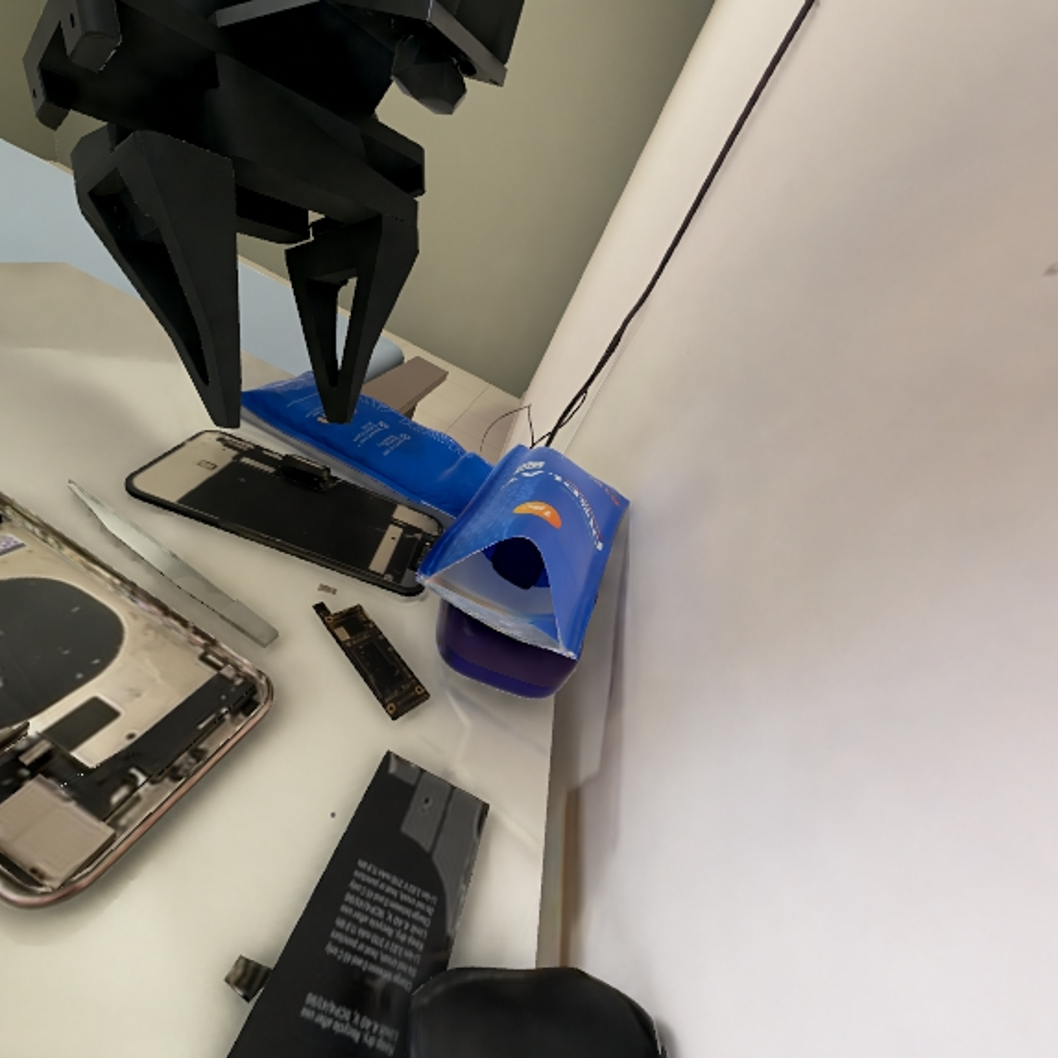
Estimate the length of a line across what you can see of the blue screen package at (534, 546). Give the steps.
Real size ≈ 7.3 cm
Edge pixels: (467, 504), (599, 587)
Apparent size = √((599 - 467)² + (587 - 504)²) = 156 px
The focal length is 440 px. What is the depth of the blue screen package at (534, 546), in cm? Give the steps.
Depth = focal length × real size / apparent size = 440 × 7.3 / 156 = 20.6 cm
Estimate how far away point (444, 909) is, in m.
0.133
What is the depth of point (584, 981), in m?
0.122
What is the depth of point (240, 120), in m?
0.119
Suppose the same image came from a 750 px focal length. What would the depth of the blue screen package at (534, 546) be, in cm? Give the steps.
Depth = focal length × real size / apparent size = 750 × 7.3 / 156 = 35.1 cm
